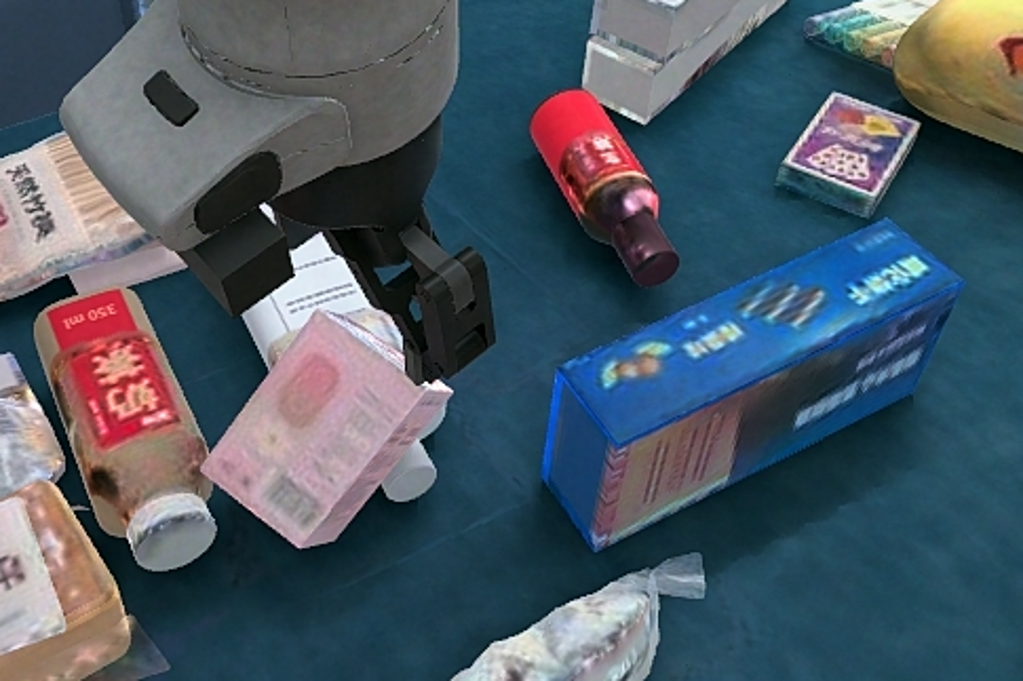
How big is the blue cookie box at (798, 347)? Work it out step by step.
Actual size: about 23.1 cm
Endpoints: (542, 476), (953, 270)
Size in the image = sqrt((953 - 542)^2 + (476 - 270)^2) = 460 px
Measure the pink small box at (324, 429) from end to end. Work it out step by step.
Actual size: about 10.1 cm
Endpoints: (259, 517), (388, 346)
Size in the image = sqrt((388 - 259)^2 + (517 - 346)^2) = 214 px
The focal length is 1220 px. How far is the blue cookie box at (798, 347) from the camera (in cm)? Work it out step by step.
Depth = focal length * actual size / size in the image = 1220 * 23.1 / 460 = 61.3 cm
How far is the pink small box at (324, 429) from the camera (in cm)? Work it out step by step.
Depth = focal length * actual size / size in the image = 1220 * 10.1 / 214 = 57.6 cm
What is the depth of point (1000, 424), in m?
0.657
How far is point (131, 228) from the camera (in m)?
0.727
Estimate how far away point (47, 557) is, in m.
0.546
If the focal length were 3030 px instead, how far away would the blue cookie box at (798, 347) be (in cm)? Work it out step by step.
Depth = focal length * actual size / size in the image = 3030 * 23.1 / 460 = 152.2 cm
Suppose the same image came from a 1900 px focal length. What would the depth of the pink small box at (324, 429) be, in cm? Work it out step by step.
Depth = focal length * actual size / size in the image = 1900 * 10.1 / 214 = 89.7 cm
